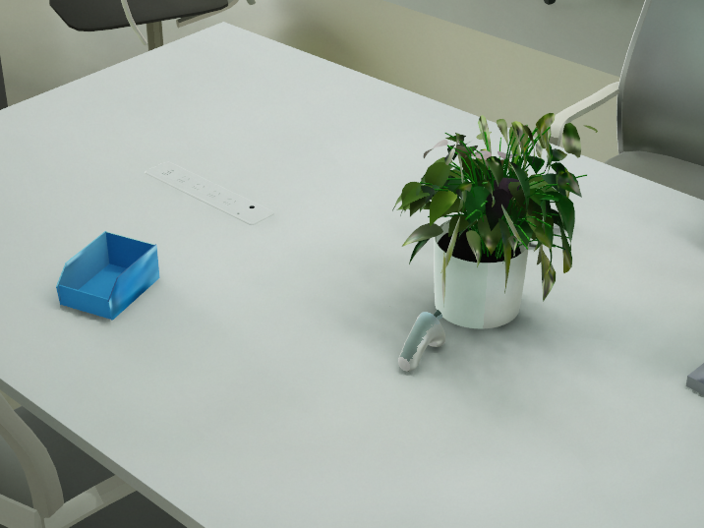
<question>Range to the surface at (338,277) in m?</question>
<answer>2.16 m.</answer>
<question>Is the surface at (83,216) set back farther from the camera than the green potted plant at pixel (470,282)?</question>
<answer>Yes.</answer>
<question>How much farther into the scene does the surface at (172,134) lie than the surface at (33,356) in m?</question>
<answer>0.64 m.</answer>
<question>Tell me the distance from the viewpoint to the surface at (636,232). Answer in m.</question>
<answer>2.29 m.</answer>
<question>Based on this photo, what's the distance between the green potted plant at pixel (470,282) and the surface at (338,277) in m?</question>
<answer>0.27 m.</answer>
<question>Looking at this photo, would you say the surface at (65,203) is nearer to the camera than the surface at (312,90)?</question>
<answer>Yes.</answer>
